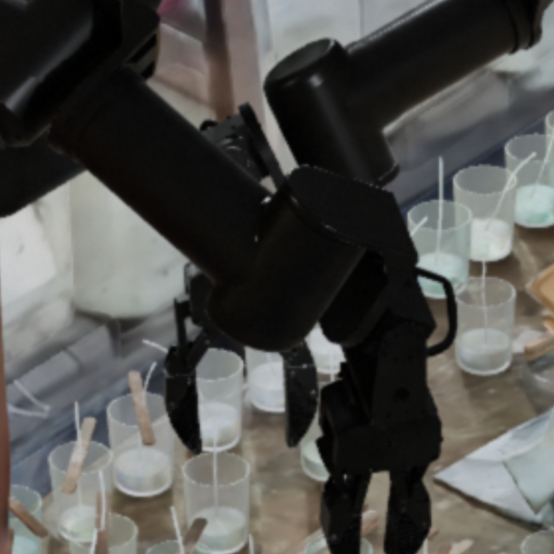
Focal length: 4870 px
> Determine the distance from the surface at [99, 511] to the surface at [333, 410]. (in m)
Looks like 0.44m.
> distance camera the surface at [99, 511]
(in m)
Maybe 3.96m.
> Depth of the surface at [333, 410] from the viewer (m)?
Its depth is about 3.56m.
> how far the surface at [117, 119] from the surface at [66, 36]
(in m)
It comes to 0.10m.
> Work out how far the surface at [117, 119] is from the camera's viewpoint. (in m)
That's 3.47m.
